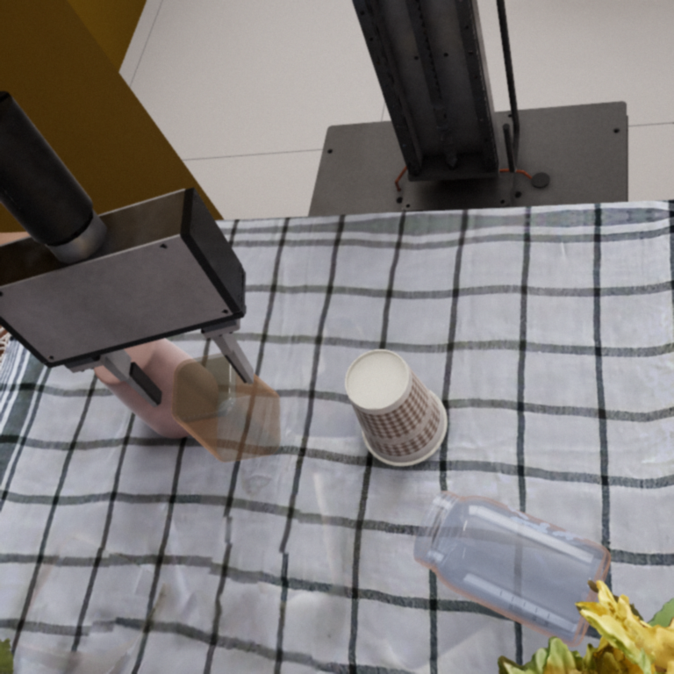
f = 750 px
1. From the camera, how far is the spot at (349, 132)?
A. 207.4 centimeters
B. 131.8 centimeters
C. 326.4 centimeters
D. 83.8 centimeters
B
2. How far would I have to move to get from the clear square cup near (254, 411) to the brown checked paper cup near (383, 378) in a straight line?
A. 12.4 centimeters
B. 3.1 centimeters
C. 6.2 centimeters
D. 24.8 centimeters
A
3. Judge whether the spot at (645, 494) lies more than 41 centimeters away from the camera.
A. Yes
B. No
A
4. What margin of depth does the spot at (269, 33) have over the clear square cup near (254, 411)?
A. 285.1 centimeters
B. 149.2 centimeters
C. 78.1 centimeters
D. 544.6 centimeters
B
